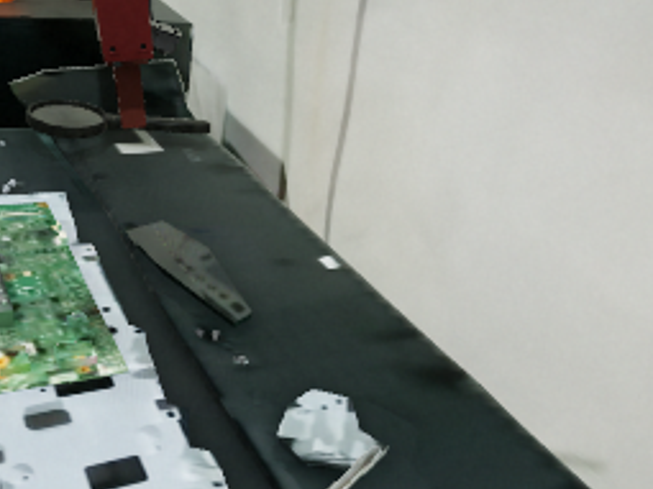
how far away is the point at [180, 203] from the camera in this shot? The distance between the camera and the point at [180, 203] comes out to 66.8 cm.
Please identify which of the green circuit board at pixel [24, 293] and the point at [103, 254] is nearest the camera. Between the green circuit board at pixel [24, 293] and the point at [103, 254], the one more in the foreground is the green circuit board at pixel [24, 293].
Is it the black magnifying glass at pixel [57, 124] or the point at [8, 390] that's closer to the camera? In the depth comparison of the black magnifying glass at pixel [57, 124] and the point at [8, 390], the closer one is the point at [8, 390].
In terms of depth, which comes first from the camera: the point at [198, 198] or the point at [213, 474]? When the point at [198, 198] and the point at [213, 474] are compared by distance to the camera, the closer is the point at [213, 474].
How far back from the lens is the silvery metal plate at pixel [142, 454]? Along the camera's viewing axis, the silvery metal plate at pixel [142, 454] is 38.1 cm out.
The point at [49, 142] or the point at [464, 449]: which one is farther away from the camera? Ranking the point at [49, 142] and the point at [464, 449] by depth, the farther comes out as the point at [49, 142].
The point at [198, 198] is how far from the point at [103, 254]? A string stretched from the point at [103, 254] to the point at [198, 198] would measure 12.9 cm.
